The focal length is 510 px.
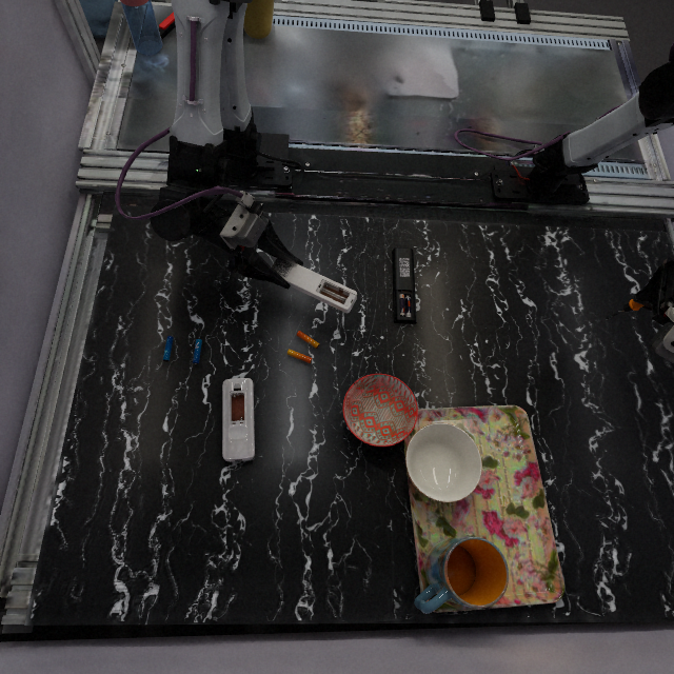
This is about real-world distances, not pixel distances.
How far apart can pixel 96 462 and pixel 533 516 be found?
2.242 feet

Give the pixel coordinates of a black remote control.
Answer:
(398, 256)

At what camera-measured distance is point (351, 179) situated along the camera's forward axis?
1032 millimetres

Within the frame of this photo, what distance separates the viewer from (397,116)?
3.642 feet

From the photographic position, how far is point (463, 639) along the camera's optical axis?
28.19 inches

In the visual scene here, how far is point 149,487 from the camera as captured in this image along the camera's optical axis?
77.6 cm

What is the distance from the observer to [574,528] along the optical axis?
79.9 cm

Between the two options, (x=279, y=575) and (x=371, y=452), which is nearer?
(x=279, y=575)

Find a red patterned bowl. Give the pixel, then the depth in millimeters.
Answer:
(372,396), 842 millimeters

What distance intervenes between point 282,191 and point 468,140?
0.423 m

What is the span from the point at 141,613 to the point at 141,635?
0.792 m

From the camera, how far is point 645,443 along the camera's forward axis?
863 mm

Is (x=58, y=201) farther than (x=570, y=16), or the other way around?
(x=570, y=16)

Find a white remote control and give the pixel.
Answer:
(332,289)

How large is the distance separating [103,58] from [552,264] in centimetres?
104.5

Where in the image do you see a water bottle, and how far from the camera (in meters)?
(141, 19), 1.042 meters

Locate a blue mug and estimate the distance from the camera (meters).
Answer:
(479, 572), 0.745 meters

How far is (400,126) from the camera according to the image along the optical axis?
3.606 ft

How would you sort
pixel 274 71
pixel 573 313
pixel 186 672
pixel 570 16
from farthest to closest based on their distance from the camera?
pixel 570 16 > pixel 274 71 > pixel 573 313 > pixel 186 672

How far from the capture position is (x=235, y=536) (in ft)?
2.485

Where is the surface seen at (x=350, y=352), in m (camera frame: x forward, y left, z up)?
(0.888, -0.023, -0.027)

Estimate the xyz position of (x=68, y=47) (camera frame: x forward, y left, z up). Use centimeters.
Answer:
(99.9, 52.6, 56.7)
